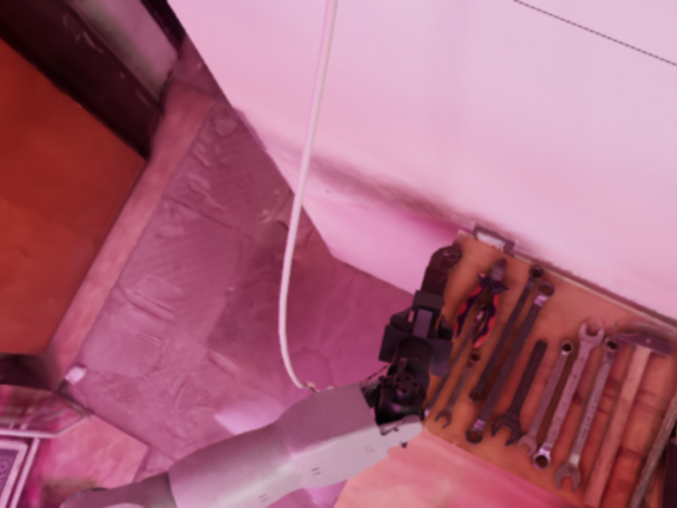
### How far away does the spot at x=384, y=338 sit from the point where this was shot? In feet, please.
4.1 feet

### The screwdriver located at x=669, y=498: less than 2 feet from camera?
No

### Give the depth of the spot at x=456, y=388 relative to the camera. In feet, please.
4.3 feet

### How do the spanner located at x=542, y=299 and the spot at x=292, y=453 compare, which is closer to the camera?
The spot at x=292, y=453

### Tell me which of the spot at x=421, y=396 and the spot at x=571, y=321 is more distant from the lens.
The spot at x=571, y=321

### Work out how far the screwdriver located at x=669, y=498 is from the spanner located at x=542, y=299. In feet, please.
1.1 feet

